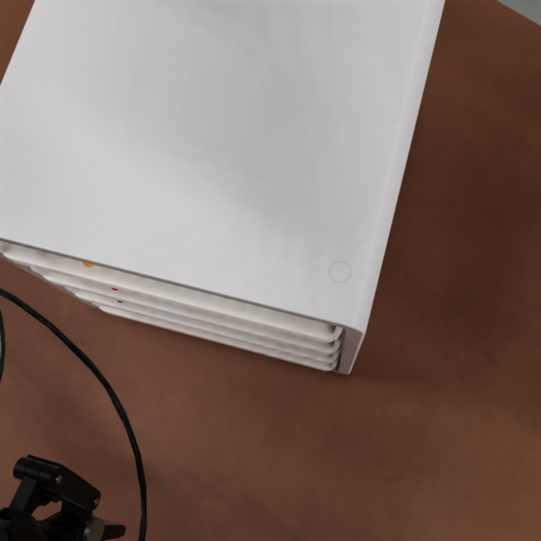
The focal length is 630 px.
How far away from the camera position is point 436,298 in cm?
65.5

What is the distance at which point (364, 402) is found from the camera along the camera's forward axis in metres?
0.635

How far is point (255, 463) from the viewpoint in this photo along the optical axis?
2.064 feet

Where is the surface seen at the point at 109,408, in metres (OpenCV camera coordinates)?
(-0.168, 0.143, 0.655)

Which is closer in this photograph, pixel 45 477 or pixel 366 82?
pixel 45 477

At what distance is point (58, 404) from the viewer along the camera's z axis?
661 mm

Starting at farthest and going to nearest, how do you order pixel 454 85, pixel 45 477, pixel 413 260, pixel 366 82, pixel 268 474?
pixel 454 85 > pixel 413 260 > pixel 268 474 > pixel 366 82 > pixel 45 477

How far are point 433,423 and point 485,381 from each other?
0.221 feet

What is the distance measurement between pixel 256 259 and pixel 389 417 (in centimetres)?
32.1

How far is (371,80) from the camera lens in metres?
0.401

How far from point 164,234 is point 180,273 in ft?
0.091

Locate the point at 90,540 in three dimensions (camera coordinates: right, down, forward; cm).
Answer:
(-10.7, 16.1, 37.6)

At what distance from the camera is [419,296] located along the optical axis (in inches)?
25.87

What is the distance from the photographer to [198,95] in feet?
1.342

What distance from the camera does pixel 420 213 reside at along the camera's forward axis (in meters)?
0.679

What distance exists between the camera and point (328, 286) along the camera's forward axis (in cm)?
37.0

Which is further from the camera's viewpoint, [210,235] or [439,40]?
[439,40]

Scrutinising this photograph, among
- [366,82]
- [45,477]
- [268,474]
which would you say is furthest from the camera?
[268,474]

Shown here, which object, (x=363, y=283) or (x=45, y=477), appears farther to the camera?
(x=363, y=283)

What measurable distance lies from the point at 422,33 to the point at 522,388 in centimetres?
37.8

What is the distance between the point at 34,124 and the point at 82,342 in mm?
317

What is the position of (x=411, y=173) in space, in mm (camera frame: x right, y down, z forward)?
(154, -106, 692)

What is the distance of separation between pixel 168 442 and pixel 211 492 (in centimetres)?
6.5
